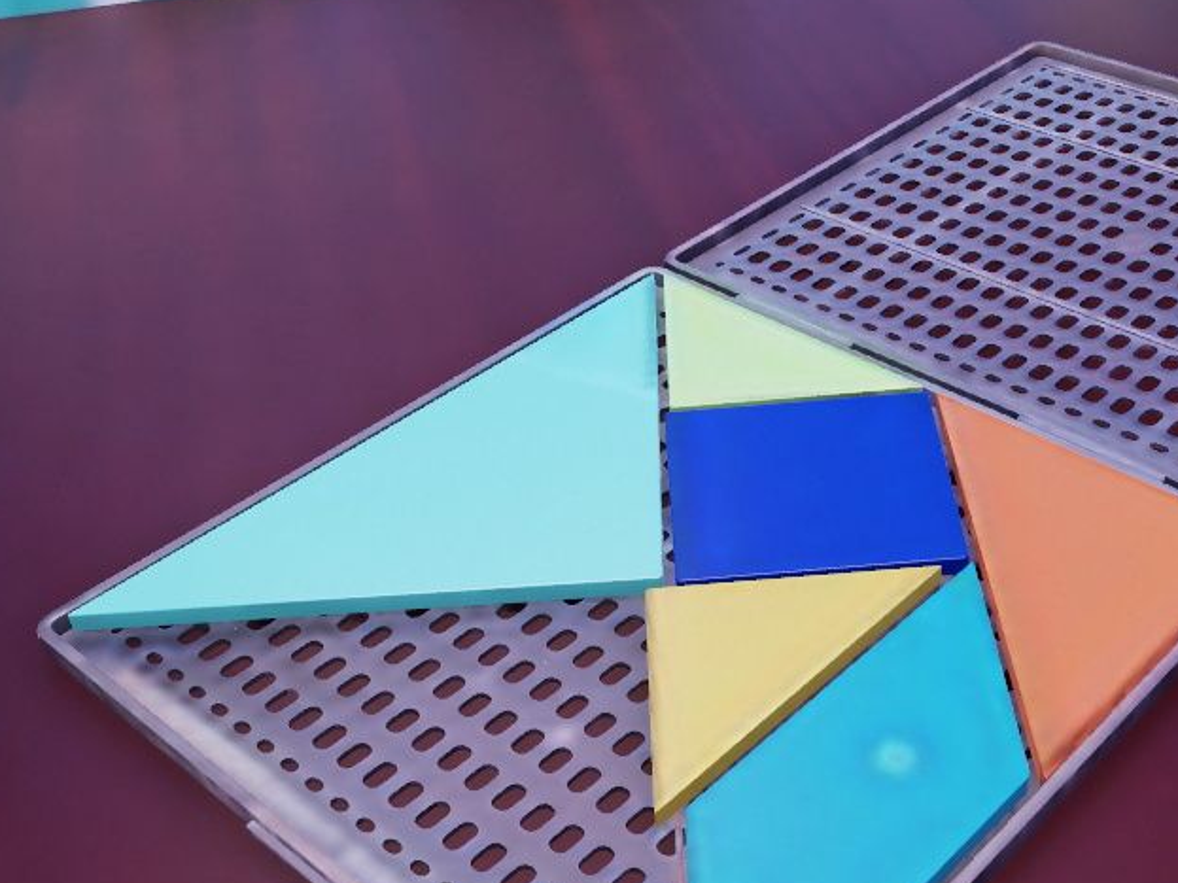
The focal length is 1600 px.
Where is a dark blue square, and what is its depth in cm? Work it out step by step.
Position in the image: (778, 519)
Opposite edges: (669, 500), (950, 482)
Apparent size = √((950 − 669)² + (500 − 482)²) = 282 px
Actual size ≈ 4.9 cm
Depth = focal length × actual size ÷ apparent size = 1600 × 4.9 ÷ 282 = 27.8 cm
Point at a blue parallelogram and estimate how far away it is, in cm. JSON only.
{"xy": [863, 766], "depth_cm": 22.9}
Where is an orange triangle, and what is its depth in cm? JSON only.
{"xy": [1050, 566], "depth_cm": 26.0}
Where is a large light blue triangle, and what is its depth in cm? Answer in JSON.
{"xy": [513, 486], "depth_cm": 28.2}
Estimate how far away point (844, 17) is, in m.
0.454
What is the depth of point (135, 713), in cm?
24.3
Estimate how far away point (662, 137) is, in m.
0.399
